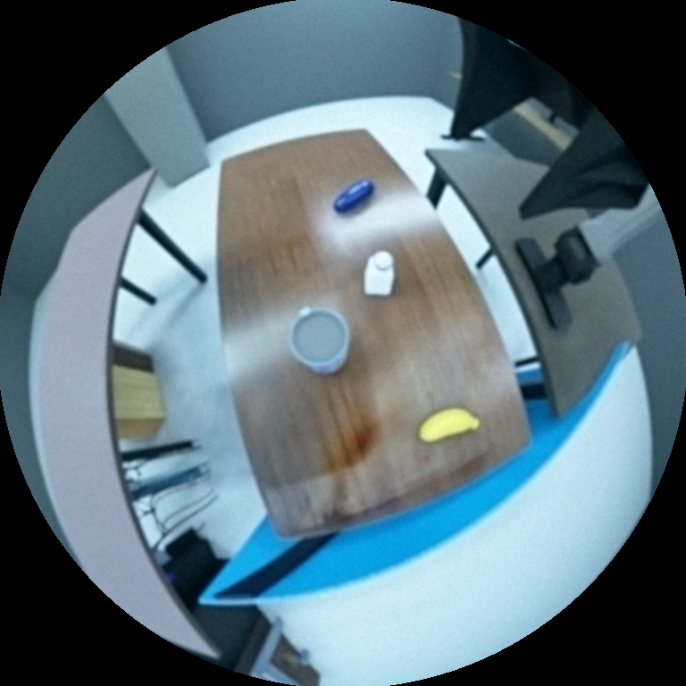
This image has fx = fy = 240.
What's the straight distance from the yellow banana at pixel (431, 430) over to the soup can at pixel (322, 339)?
19.2 cm
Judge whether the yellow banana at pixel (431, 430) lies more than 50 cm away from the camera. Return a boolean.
False
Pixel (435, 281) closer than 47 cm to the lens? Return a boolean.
True
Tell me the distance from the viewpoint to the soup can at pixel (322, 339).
27.5 cm
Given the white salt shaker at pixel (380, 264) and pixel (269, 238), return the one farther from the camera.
Pixel (269, 238)
